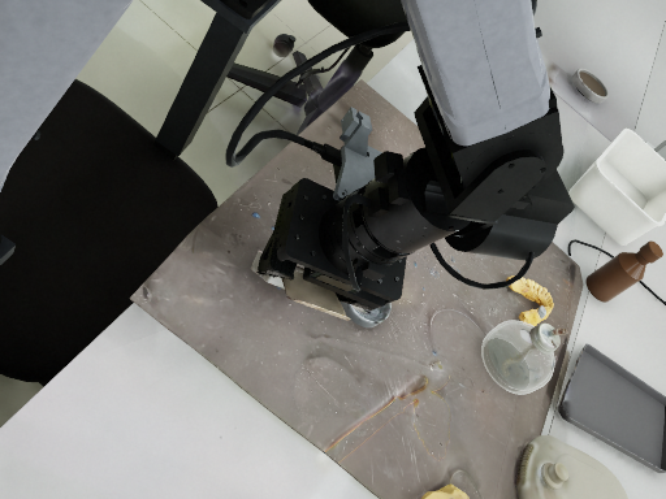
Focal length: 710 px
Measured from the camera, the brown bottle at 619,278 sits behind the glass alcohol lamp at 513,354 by 0.169 m.
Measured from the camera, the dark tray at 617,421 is 0.757 m away.
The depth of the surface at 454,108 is 0.350 m.
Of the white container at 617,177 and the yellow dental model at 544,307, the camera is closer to the yellow dental model.
